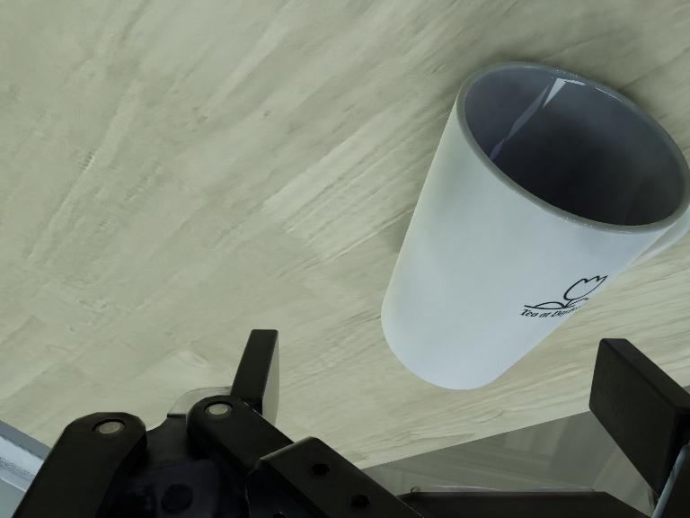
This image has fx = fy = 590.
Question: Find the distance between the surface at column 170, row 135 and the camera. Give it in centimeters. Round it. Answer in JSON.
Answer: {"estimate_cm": 29}

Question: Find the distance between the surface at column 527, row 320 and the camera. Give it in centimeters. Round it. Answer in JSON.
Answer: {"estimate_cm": 22}

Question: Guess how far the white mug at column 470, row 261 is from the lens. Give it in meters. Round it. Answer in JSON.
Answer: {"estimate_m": 0.20}

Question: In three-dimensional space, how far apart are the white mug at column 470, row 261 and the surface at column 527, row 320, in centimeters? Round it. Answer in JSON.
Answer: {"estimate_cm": 4}

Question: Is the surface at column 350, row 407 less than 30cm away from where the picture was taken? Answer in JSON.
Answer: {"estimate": false}

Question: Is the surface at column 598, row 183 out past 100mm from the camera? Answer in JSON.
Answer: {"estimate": true}

